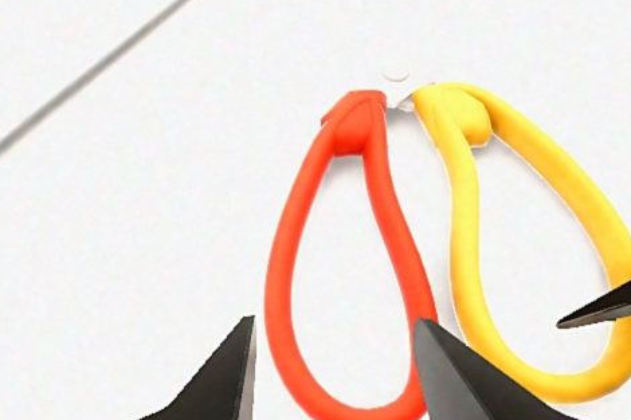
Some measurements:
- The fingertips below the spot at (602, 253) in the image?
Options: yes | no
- yes
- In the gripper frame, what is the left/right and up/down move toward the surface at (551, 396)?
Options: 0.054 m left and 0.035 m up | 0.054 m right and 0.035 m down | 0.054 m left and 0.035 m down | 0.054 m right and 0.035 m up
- 0.054 m right and 0.035 m down
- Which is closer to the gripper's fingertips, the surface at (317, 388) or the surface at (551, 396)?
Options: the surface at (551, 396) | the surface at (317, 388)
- the surface at (317, 388)
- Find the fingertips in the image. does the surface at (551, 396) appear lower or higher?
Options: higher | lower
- lower
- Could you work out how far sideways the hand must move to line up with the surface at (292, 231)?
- 0.006 m left
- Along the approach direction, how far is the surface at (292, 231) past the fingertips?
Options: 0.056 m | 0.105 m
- 0.056 m
